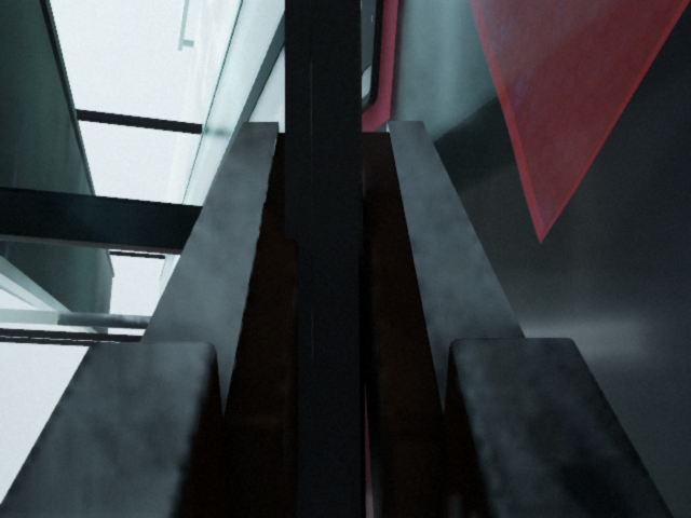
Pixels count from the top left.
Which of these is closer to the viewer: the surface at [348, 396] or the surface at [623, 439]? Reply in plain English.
That would be the surface at [623, 439].

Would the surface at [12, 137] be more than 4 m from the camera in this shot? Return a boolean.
False

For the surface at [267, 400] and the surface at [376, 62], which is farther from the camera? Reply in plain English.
The surface at [376, 62] is the more distant one.

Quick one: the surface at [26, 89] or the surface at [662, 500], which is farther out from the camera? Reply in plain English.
the surface at [26, 89]

